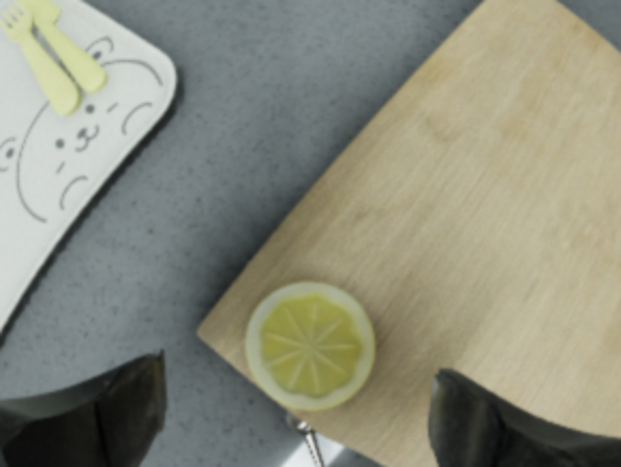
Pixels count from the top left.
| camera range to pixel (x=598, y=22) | 0.24 meters |
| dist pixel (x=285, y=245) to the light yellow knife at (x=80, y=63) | 0.19 meters |
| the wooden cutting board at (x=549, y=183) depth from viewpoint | 0.19 meters |
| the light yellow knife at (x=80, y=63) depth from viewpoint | 0.22 meters |
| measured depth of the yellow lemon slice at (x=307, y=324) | 0.17 meters |
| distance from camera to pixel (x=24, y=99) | 0.22 meters |
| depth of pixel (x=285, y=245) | 0.18 meters |
